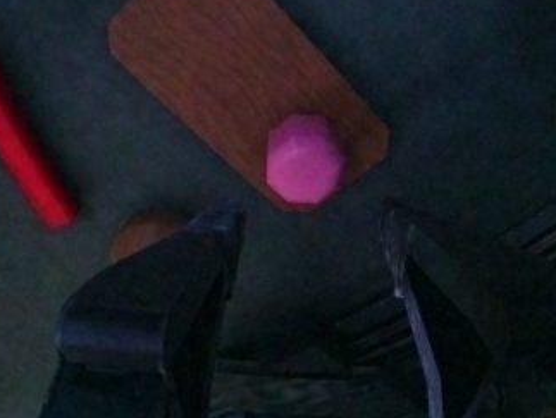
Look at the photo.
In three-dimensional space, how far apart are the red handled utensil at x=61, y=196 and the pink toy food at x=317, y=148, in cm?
Approximately 11.3 centimeters
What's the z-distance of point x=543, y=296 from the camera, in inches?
Approximately 2.9 inches
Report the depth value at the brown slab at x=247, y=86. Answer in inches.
Approximately 6.5 inches
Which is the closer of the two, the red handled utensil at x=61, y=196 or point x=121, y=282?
Point x=121, y=282
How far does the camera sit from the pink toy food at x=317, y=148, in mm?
Approximately 152 millimeters
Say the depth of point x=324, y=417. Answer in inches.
Approximately 9.9 inches
